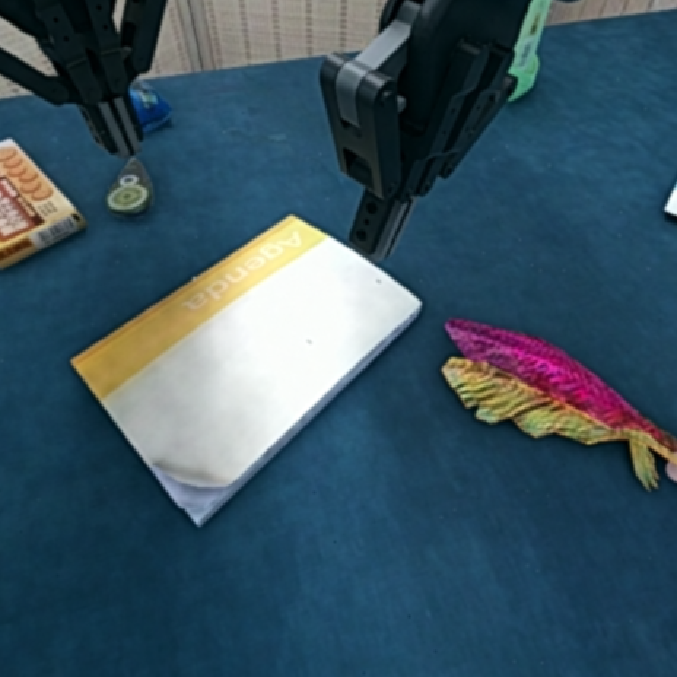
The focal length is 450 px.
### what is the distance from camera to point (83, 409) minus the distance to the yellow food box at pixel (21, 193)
-8.0 cm

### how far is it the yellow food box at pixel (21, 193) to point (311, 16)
64.5 cm

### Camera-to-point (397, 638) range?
23.6 cm

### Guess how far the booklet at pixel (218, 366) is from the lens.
29.6 cm

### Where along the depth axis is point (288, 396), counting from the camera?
28.8 cm

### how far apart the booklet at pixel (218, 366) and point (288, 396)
5.2 cm

